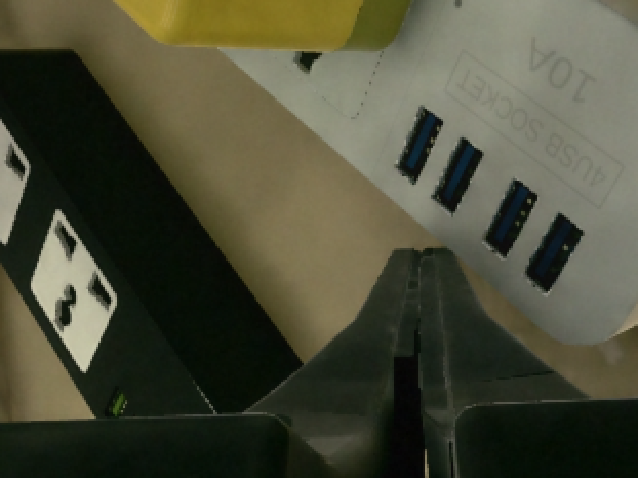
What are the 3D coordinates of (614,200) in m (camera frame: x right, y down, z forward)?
(0.044, -0.006, 0.121)

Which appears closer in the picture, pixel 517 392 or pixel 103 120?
pixel 517 392

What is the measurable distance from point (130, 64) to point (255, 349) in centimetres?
9.6

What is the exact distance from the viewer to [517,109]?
0.13 m

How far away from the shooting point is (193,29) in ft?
0.38

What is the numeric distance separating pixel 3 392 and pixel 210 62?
0.654 feet

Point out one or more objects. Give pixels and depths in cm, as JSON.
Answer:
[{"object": "black power strip", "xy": [101, 253], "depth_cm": 22.9}]

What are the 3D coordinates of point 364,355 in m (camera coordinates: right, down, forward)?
(0.005, 0.014, 0.099)

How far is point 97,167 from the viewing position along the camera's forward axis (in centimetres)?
24.7

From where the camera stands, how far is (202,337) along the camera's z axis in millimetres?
219

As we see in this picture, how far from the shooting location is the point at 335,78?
0.520ft

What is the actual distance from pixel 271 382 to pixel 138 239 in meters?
0.05

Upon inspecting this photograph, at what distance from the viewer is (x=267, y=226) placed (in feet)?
0.75

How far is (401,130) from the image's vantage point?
0.15 metres

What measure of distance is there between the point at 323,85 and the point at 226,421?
127 millimetres

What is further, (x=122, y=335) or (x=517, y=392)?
(x=122, y=335)

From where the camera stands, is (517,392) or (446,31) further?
(446,31)

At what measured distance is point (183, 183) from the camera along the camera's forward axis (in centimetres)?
25.2
